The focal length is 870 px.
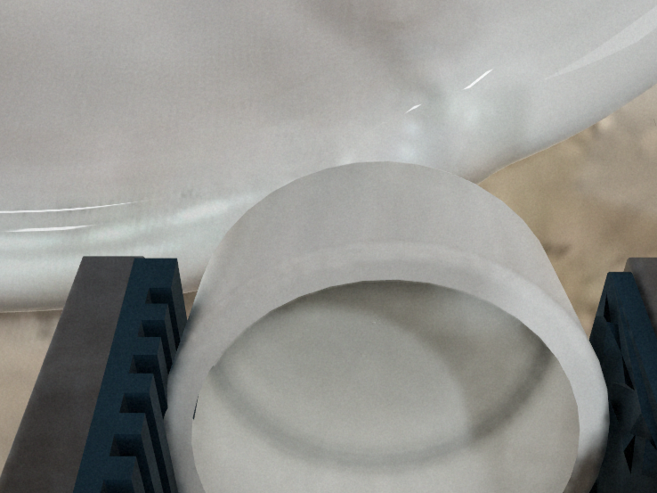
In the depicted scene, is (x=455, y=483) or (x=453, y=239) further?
(x=455, y=483)

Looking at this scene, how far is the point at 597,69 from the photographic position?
0.457ft

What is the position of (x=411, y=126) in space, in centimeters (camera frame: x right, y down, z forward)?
(1.3, -1.9, 13.6)

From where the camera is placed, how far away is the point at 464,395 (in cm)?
10.2

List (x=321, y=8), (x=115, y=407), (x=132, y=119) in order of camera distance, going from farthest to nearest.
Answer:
(x=321, y=8)
(x=132, y=119)
(x=115, y=407)

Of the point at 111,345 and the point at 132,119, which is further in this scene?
the point at 132,119

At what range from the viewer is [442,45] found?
13.9 cm

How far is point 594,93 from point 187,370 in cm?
9.4

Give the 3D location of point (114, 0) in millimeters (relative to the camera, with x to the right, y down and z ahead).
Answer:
(-49, -56, 199)

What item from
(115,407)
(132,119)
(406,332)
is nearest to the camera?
(115,407)

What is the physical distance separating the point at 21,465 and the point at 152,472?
0.011 metres

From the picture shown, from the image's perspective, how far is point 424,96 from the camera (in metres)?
0.135

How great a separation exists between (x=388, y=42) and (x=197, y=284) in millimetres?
50

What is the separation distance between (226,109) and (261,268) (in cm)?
7.6

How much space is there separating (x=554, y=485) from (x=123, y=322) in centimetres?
4.6

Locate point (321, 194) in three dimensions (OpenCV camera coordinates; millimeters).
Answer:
(-1, -5, 81)

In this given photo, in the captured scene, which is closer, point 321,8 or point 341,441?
point 341,441

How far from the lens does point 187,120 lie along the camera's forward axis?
0.141 meters

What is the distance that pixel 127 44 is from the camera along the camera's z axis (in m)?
0.179

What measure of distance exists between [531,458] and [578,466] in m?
0.015

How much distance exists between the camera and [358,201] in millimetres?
78

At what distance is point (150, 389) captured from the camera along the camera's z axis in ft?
0.230

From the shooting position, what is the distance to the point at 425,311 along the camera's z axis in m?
0.097
